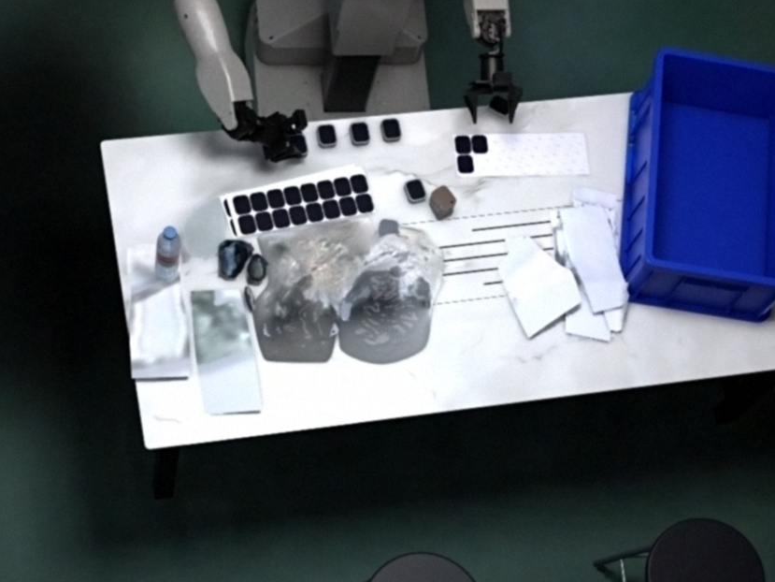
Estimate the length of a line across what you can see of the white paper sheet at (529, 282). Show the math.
True span ≈ 15.7 cm
Opposite edges: (507, 293), (564, 266)
Span in the image = √((564 − 507)² + (293 − 266)²) = 63 px
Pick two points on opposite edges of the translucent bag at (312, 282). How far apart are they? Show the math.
True span ≈ 35.2 cm
Opposite edges: (308, 362), (316, 224)
Span in the image = √((316 − 308)² + (362 − 224)²) = 138 px
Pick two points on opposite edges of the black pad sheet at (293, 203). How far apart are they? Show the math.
True span ≈ 35.1 cm
Opposite edges: (231, 215), (369, 190)
Span in the image = √((369 − 231)² + (215 − 190)²) = 140 px
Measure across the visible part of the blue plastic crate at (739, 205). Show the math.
True span ≈ 64.3 cm
Opposite edges: (708, 315), (725, 58)
Span in the image = √((725 − 708)² + (315 − 58)²) = 258 px
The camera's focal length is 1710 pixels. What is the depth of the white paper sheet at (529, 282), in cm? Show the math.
Distance = focal length × true span / span in the image = 1710 × 15.7 / 63 = 426.1 cm
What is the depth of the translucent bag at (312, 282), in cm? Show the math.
Distance = focal length × true span / span in the image = 1710 × 35.2 / 138 = 436.2 cm
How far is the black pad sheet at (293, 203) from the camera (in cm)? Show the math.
Distance = focal length × true span / span in the image = 1710 × 35.1 / 140 = 428.7 cm
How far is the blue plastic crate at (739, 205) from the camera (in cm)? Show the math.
Distance = focal length × true span / span in the image = 1710 × 64.3 / 258 = 426.2 cm
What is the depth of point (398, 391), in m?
4.12
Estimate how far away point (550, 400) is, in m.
4.97
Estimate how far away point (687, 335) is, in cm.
427.8
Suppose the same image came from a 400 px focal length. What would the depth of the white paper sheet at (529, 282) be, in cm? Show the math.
Distance = focal length × true span / span in the image = 400 × 15.7 / 63 = 99.7 cm
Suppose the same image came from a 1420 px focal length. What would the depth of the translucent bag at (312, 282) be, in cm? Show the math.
Distance = focal length × true span / span in the image = 1420 × 35.2 / 138 = 362.2 cm
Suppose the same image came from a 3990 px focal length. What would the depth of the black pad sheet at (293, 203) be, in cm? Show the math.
Distance = focal length × true span / span in the image = 3990 × 35.1 / 140 = 1000.4 cm
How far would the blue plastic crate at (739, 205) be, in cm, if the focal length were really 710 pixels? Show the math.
Distance = focal length × true span / span in the image = 710 × 64.3 / 258 = 176.9 cm
